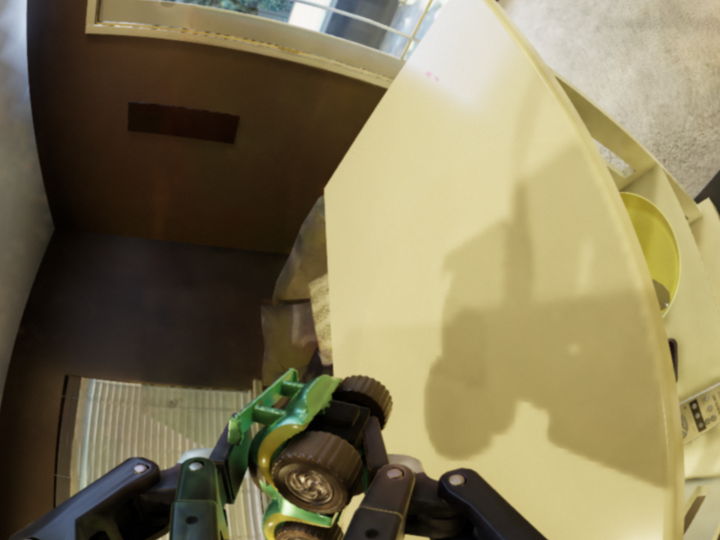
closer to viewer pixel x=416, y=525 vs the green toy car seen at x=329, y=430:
pixel x=416, y=525
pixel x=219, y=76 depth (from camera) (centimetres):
164.1
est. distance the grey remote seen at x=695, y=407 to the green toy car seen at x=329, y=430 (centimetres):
39.5
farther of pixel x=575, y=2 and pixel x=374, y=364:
pixel x=575, y=2
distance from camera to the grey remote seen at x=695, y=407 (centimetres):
24.4
